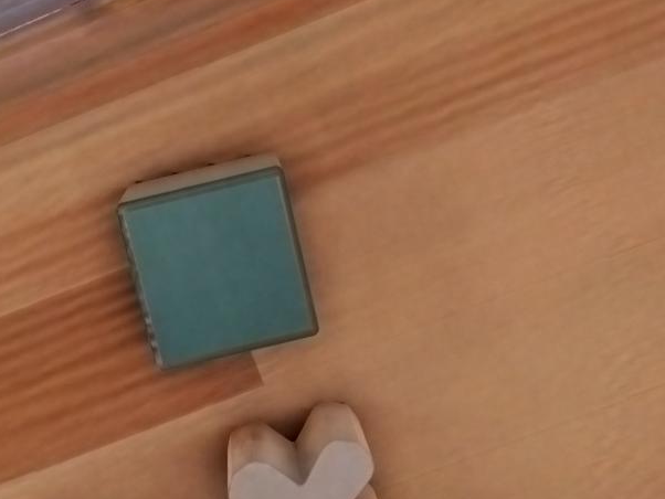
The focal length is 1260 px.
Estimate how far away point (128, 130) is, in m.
0.233
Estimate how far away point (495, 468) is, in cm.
25.0
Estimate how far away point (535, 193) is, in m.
0.236
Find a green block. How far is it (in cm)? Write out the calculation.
Position in the image: (236, 220)
Edges: (194, 170), (238, 354)
Span in pixels = √((238 − 194)² + (354 − 170)²) = 189 px
Physical span ≈ 3.4 cm
Distance from the camera = focal length × physical span / span in pixels = 1260 × 3.4 / 189 = 22.7 cm
